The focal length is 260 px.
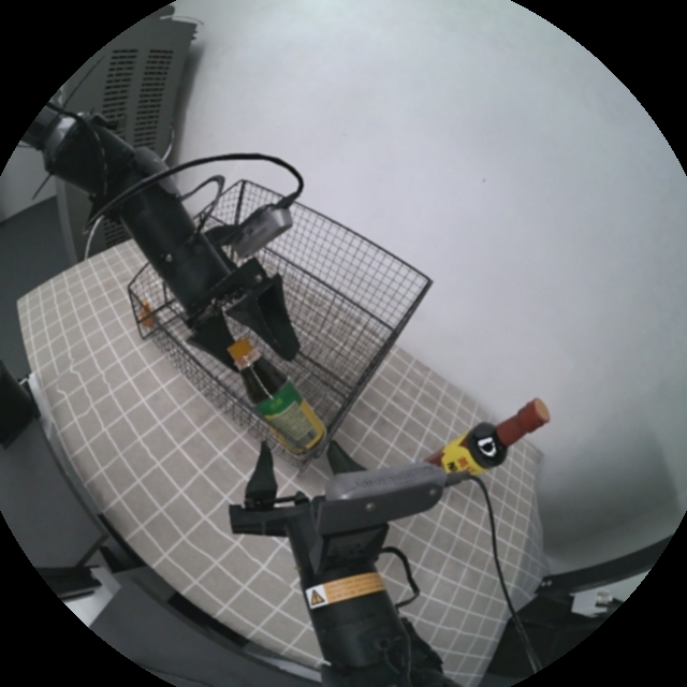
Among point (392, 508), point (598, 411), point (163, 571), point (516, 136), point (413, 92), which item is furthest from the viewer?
point (598, 411)

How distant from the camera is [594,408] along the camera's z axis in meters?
0.40

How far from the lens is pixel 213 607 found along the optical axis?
0.556 feet

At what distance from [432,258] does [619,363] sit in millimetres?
469

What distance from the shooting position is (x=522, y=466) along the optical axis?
0.48 meters

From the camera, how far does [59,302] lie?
12.56 inches

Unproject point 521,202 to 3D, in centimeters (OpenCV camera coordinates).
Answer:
(28.9, -22.9, 31.6)

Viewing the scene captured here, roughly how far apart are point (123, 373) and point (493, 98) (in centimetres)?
73.7

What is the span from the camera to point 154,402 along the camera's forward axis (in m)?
0.32

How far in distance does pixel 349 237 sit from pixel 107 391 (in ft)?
1.72

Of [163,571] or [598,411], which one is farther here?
[598,411]

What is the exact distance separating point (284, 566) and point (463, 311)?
51.3cm

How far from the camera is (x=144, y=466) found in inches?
9.95

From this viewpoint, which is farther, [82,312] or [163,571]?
[82,312]

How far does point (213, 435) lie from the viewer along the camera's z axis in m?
0.33

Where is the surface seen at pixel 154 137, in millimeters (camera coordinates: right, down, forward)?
(-546, -592, 449)

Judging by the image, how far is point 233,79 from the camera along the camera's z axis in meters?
0.38
